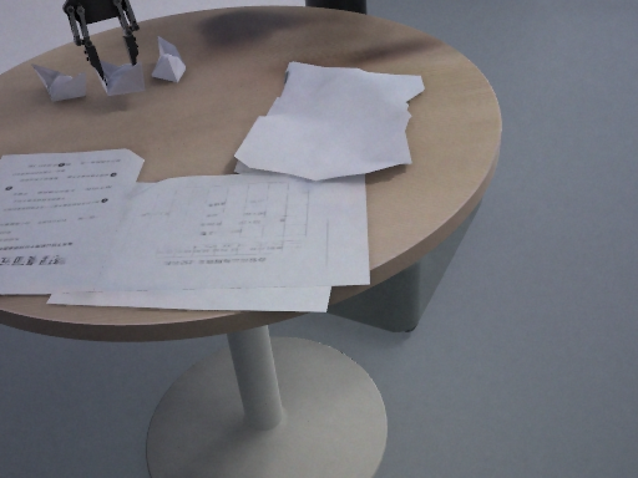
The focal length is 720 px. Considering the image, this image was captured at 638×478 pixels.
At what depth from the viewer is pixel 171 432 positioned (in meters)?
1.491

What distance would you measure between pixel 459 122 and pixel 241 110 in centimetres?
31.3

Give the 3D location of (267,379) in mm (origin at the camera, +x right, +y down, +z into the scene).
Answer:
(-98, 265, 1359)

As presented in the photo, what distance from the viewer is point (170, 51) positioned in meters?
1.169

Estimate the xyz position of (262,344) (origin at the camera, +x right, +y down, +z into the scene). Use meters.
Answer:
(-0.103, 0.191, 1.303)

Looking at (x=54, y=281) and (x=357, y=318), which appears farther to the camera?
(x=357, y=318)

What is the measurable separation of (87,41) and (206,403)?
0.824 m

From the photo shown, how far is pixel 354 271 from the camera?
747mm

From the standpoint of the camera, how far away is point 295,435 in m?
1.452

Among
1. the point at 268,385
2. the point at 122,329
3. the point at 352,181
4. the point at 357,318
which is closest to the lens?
the point at 122,329

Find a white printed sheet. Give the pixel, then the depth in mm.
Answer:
(201, 248), 797 mm

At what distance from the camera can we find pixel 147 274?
77.0 centimetres

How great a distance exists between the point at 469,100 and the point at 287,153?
0.934ft

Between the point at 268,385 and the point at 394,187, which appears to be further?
the point at 268,385

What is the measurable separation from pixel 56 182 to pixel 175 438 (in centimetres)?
73.1

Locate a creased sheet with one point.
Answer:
(365,111)

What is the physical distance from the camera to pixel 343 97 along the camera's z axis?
102.4cm

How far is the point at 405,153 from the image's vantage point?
0.896m

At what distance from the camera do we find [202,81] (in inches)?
44.39
